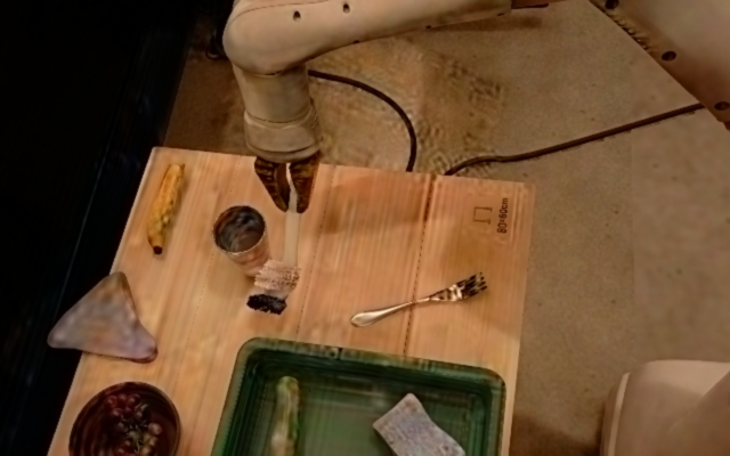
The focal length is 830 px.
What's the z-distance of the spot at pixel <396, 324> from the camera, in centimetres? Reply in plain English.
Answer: Close to 112.7 cm.
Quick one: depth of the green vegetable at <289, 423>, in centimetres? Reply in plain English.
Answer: I'd estimate 104.3 cm.
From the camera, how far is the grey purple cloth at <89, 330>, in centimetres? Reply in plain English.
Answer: About 116.4 cm from the camera.
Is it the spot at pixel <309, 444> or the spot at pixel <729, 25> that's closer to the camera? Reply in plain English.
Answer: That would be the spot at pixel <729, 25>.
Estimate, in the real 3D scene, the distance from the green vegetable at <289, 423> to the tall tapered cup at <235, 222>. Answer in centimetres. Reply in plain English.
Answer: Looks like 28.6 cm.
